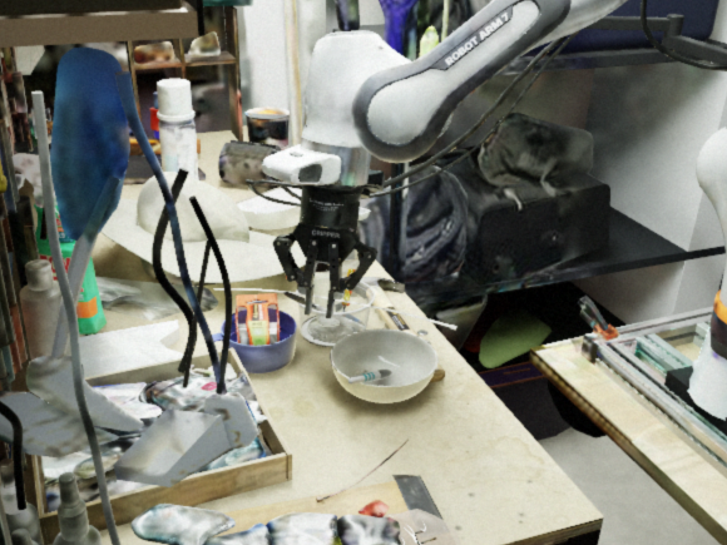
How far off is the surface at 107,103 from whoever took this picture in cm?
52.7
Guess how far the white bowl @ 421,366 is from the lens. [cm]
111.1
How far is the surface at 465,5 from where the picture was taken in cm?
188.5
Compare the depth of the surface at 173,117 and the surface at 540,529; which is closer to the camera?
surface at 540,529
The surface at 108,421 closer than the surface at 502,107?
Yes
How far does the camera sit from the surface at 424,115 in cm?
85.5
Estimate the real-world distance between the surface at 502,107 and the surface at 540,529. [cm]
183.4
